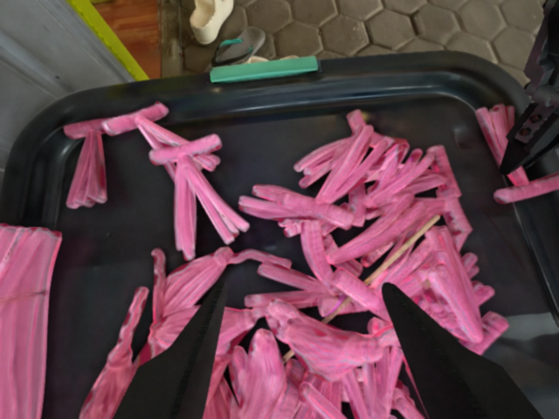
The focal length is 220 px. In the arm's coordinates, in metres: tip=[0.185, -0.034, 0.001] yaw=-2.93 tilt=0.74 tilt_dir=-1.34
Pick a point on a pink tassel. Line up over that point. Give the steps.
Pink tassel: pixel (185, 241)
Where the gripper would land: (294, 272)
Error right in the picture ≈ -0.083 m
Error up in the picture ≈ 0.023 m
Picture right, in the arm's axes = (cos(yaw), sin(yaw)) = (cos(-2.93), sin(-2.93)) = (-0.978, -0.210)
Picture up, in the arm's axes = (-sin(yaw), cos(yaw)) = (0.210, -0.978)
Move = error right × picture right + error up × picture up = -0.083 × (-0.978, -0.210) + 0.023 × (0.210, -0.978) = (0.086, -0.005) m
Goal = tip + move = (0.185, -0.034) + (0.086, -0.005) = (0.271, -0.039) m
Length of the move = √(0.086² + (-0.005)²) = 0.086 m
Lined up before moving (within 0.02 m)? 0.086 ≥ 0.02, so no
